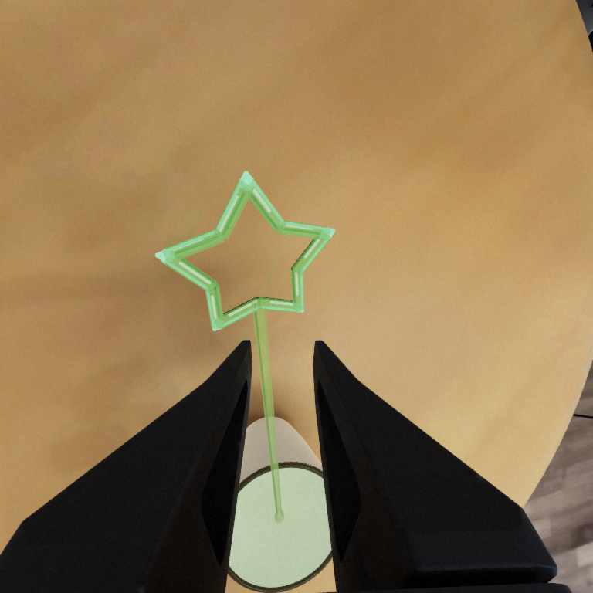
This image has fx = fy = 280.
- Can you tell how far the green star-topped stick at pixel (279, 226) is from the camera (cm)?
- The distance between the camera and the green star-topped stick at pixel (279, 226) comes out to 7 cm.
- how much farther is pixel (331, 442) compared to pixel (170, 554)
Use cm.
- With pixel (170, 554) set to zero depth, pixel (331, 442) sits at 5 cm.
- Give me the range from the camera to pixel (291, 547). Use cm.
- As far as I can tell, pixel (291, 547) is 19 cm from the camera.
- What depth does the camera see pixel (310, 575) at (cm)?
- In camera coordinates, pixel (310, 575) has a depth of 17 cm.
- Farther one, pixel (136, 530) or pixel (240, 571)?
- Between pixel (136, 530) and pixel (240, 571), the object deeper in the scene is pixel (240, 571).
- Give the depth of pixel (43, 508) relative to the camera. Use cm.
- The distance between the lens and pixel (43, 508) is 4 cm.
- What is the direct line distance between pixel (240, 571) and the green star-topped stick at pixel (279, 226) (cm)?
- The distance from pixel (240, 571) to the green star-topped stick at pixel (279, 226) is 21 cm.
